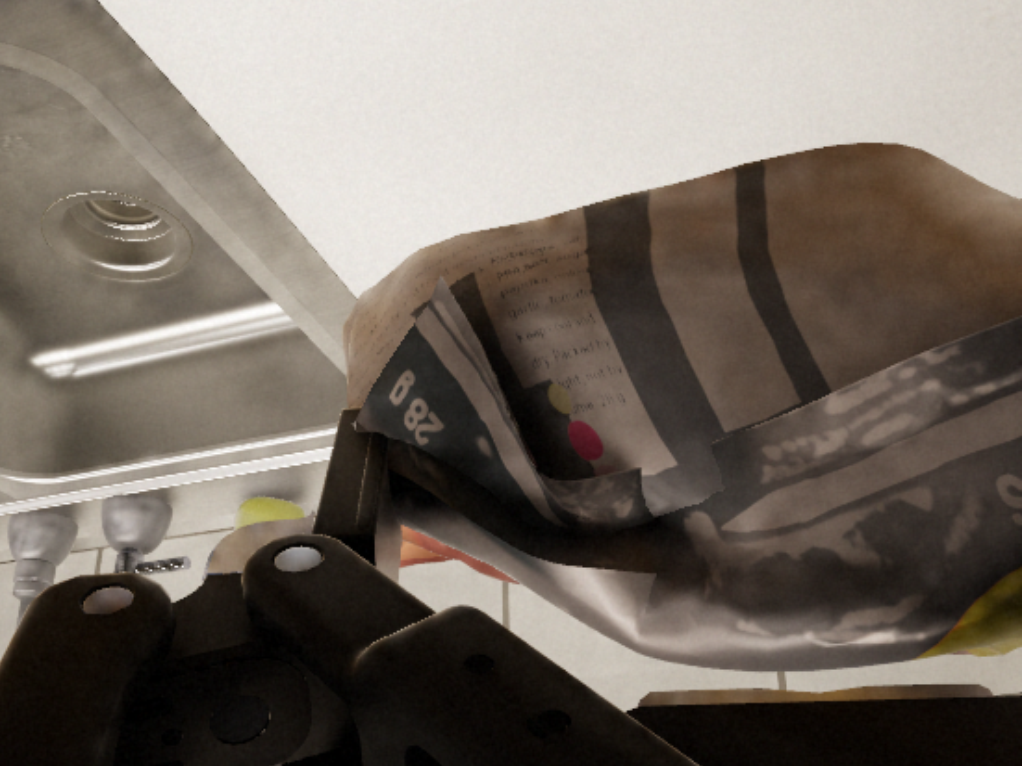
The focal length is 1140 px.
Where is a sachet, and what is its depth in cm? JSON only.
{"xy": [824, 329], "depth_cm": 12.8}
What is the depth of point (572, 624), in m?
0.87
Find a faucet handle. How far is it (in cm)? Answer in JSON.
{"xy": [128, 557], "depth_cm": 95.0}
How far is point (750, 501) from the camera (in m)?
0.13
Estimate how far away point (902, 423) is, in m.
0.12
